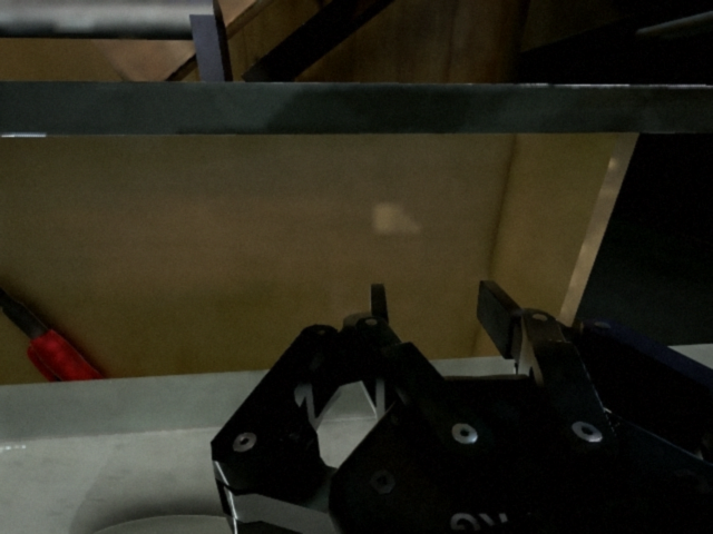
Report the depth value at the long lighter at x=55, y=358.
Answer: Maybe 29.6 cm.
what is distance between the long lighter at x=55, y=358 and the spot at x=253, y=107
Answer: I'd say 32.8 cm.
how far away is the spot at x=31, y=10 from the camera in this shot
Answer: I'd say 13.1 cm.
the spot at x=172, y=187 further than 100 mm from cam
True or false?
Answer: true
